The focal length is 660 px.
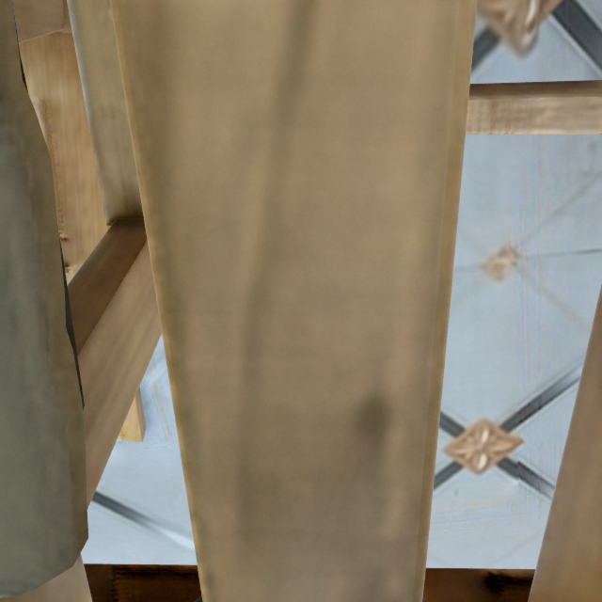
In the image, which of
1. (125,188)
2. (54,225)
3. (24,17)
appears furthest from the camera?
(24,17)

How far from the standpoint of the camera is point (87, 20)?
1.018 ft

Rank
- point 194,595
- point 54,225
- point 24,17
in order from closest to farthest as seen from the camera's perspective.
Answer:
1. point 54,225
2. point 194,595
3. point 24,17

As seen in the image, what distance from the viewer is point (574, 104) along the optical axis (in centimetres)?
32.6

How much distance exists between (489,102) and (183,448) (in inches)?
12.00

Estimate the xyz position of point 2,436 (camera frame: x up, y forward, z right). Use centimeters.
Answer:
(-1.1, 5.1, -2.3)

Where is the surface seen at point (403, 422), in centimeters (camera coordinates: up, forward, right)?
(-1.1, 6.1, 0.9)

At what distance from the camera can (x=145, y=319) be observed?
1.075ft

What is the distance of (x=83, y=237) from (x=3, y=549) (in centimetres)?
57.8

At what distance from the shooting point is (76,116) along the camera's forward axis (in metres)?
0.540

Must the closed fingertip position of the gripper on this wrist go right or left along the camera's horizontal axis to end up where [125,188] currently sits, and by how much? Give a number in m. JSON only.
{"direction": "left", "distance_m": 0.095}

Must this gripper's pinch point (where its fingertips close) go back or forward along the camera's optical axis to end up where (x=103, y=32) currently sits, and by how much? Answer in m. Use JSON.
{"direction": "forward", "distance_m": 0.206}

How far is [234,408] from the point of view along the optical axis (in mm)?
60

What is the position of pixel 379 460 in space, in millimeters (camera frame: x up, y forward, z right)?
(-15, 63, 7)

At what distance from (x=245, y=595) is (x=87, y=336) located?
19.5 cm

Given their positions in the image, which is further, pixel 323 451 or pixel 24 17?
pixel 24 17

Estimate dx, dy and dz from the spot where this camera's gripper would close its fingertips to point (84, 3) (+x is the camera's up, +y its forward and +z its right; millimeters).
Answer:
(190, 200, -102)

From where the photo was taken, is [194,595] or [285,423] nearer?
[285,423]

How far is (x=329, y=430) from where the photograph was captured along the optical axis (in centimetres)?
6.1

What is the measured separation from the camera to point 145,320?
32.8 cm

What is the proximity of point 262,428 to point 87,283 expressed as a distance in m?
0.247

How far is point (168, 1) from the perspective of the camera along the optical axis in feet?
0.145

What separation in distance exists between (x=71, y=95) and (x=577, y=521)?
531 millimetres

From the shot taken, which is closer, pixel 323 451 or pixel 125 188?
pixel 323 451

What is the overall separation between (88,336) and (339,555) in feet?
0.662

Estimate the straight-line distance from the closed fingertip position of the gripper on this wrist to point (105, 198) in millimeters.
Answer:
288

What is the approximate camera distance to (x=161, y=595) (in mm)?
183
